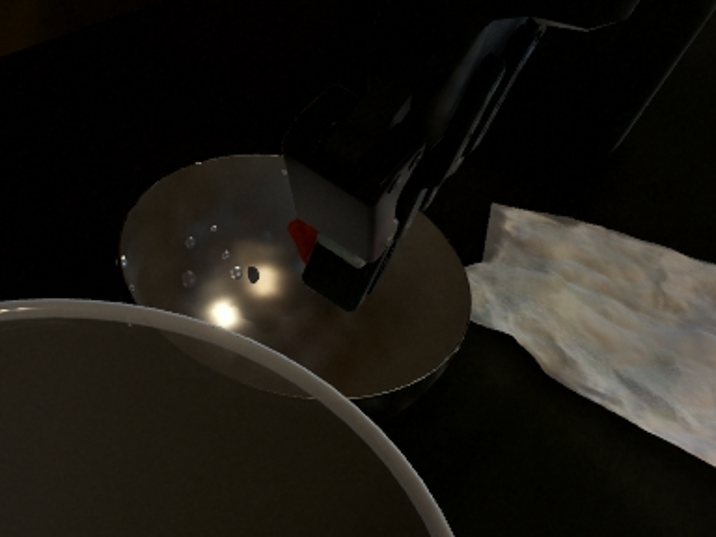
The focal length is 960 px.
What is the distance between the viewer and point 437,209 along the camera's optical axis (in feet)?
1.56

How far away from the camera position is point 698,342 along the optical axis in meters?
0.43

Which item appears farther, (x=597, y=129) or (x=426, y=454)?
(x=597, y=129)

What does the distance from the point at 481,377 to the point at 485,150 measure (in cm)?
16.1

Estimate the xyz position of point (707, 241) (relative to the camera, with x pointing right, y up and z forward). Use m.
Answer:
(0.186, 0.014, 0.514)

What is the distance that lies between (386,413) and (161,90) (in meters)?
0.26

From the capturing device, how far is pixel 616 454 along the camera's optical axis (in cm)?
38.3

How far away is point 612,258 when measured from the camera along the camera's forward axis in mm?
472

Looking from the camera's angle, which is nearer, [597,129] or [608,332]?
[608,332]

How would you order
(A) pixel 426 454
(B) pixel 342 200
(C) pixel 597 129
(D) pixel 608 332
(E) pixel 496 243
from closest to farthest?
(B) pixel 342 200, (A) pixel 426 454, (D) pixel 608 332, (E) pixel 496 243, (C) pixel 597 129

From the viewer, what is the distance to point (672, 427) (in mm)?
378

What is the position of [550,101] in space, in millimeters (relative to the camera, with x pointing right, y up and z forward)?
(98, 85, 489)

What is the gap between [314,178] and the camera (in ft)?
0.75

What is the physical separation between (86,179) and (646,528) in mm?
276

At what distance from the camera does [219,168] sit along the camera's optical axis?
0.36m

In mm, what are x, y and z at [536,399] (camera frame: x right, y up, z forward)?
(73, -54, 395)

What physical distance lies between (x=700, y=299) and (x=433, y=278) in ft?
0.56

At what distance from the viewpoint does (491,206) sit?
19.07 inches

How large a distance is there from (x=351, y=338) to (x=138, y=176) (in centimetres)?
13.5

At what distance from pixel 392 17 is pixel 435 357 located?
15.1cm

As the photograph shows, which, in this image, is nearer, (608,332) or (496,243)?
(608,332)

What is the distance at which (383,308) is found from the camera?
1.242ft

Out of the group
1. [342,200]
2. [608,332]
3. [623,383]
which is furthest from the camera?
[608,332]
